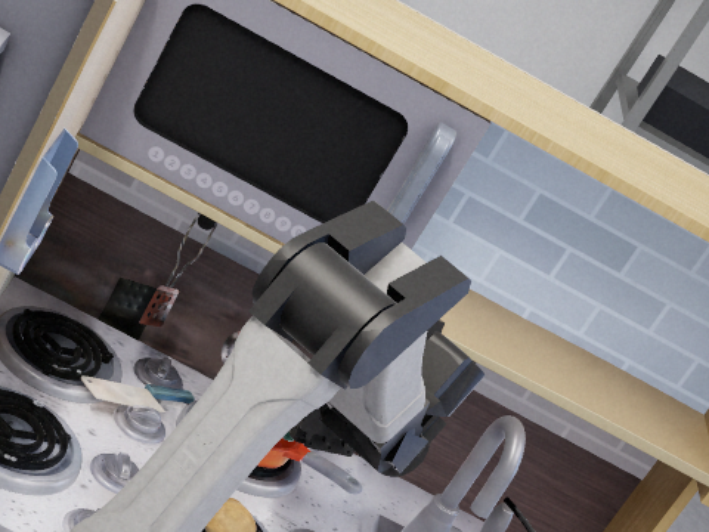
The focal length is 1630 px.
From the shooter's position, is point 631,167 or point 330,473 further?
point 330,473

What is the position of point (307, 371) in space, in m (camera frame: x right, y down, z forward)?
(-0.030, 0.067, 1.039)

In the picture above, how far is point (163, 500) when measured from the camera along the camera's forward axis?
1043mm

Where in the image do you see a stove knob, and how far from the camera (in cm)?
[161,367], 163.8 cm

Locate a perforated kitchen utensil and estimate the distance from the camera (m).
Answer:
(169, 293), 1.614 m

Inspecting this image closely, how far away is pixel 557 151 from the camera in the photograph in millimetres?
1411

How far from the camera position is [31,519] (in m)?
1.369

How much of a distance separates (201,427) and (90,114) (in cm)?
47.5

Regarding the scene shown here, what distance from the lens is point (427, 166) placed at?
1.399 m

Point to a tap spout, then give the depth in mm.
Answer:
(482, 509), 1501 mm

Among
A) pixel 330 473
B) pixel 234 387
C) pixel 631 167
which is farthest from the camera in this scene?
pixel 330 473

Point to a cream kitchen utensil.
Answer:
(139, 395)

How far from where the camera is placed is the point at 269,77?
55.72 inches

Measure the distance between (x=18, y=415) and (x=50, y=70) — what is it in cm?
39.0

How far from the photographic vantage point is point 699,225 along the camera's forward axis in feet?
4.682

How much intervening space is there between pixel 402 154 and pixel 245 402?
43.9cm

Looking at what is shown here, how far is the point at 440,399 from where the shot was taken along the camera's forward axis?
135.4cm

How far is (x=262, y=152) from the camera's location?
1444 millimetres

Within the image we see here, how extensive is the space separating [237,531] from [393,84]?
16.22 inches

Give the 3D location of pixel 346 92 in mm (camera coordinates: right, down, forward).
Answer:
(-7, -151, 1415)

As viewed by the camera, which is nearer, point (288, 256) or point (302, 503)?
point (288, 256)
